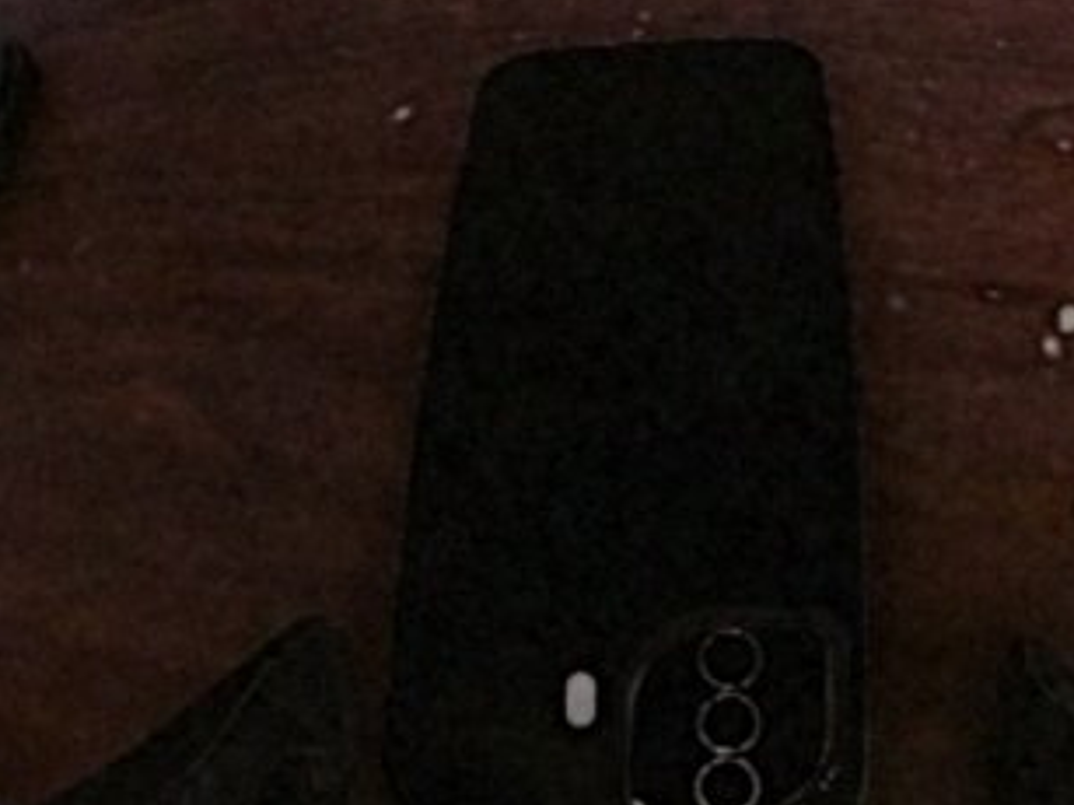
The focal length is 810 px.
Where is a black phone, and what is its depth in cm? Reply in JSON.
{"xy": [606, 526], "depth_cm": 11.7}
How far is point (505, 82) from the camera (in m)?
0.156
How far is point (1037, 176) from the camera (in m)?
0.144
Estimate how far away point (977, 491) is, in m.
0.122
